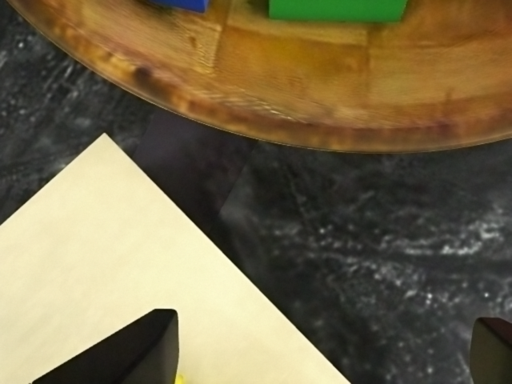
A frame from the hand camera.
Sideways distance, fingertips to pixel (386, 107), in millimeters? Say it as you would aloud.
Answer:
right thirty-three millimetres
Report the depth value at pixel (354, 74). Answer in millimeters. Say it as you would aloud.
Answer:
two hundred seventy-two millimetres
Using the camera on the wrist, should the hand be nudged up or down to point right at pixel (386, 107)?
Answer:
up
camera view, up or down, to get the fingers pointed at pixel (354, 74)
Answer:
up
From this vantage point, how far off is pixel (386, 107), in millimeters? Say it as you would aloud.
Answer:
two hundred twenty-six millimetres
